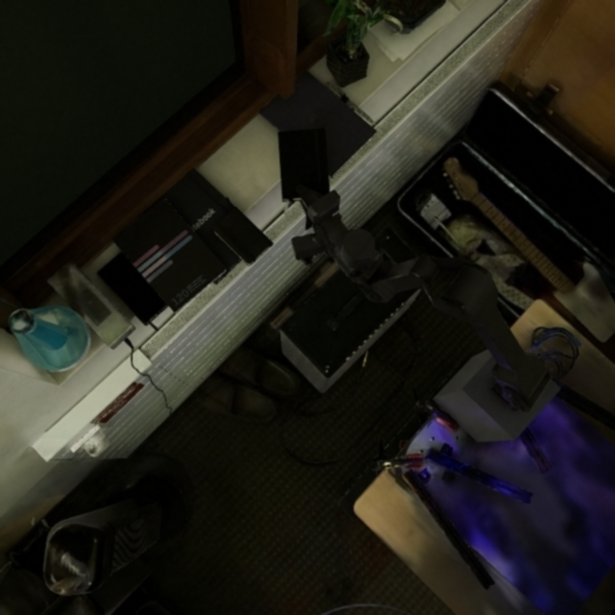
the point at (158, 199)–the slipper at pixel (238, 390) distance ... 1.08 meters
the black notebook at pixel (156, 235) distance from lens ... 1.33 meters
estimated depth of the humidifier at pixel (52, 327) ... 1.15 meters
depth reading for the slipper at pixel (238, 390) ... 2.31 meters
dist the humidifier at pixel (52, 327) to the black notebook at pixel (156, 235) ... 0.29 meters
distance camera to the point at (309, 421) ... 2.36 meters
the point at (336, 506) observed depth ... 2.30 meters
